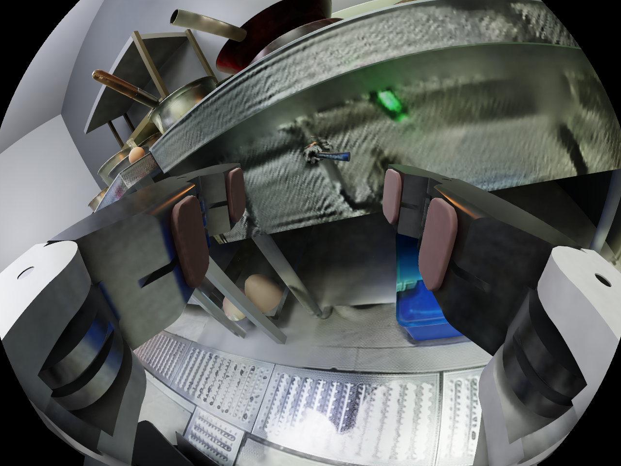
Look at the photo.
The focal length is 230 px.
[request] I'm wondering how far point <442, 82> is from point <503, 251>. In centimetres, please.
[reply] 29.5
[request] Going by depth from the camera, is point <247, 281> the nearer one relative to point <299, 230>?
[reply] Yes
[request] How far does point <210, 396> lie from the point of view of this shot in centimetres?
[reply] 70.5
